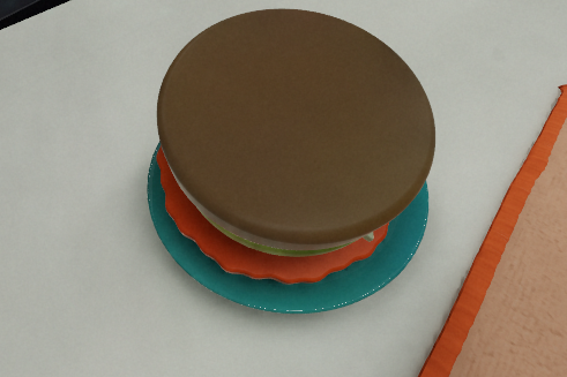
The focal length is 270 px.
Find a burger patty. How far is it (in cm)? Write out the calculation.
Position in the image: (276, 96)
Edge pixels: (158, 129), (435, 129)
Size in pixels = 435 - 158 = 277 px
True size ~ 6.4 cm
Distance = focal length * true size / size in pixels = 270 * 6.4 / 277 = 6.2 cm
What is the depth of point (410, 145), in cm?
6.3
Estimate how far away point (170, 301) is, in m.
0.09
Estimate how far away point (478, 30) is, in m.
0.16
